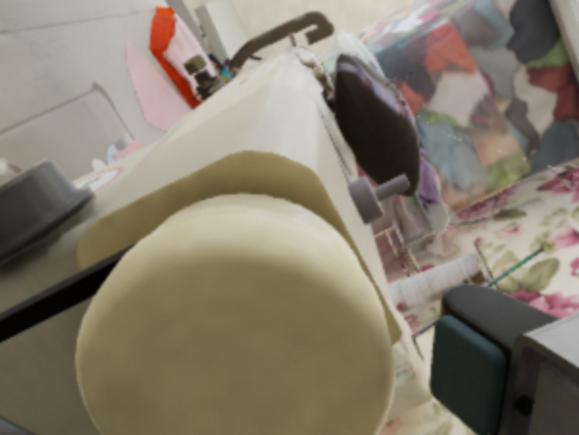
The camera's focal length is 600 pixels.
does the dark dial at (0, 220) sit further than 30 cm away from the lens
No
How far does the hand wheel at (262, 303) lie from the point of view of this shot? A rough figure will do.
13 cm
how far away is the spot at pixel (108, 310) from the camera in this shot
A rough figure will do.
13 cm
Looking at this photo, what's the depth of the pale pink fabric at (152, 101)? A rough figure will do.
78 cm
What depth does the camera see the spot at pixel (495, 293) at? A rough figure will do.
14 cm
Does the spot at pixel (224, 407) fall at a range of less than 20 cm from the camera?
Yes
